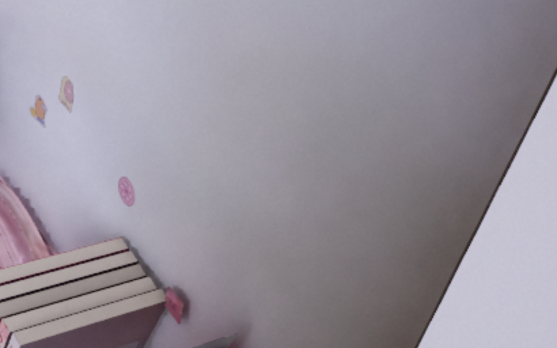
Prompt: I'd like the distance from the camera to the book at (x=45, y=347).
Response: 101.9 centimetres

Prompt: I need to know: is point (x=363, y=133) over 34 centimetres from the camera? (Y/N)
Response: Y

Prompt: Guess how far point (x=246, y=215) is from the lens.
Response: 95.9 centimetres

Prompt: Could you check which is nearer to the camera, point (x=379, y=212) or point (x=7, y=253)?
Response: Point (x=379, y=212)

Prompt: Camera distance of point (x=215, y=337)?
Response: 104.6 centimetres

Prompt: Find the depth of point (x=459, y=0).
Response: 71.9 centimetres

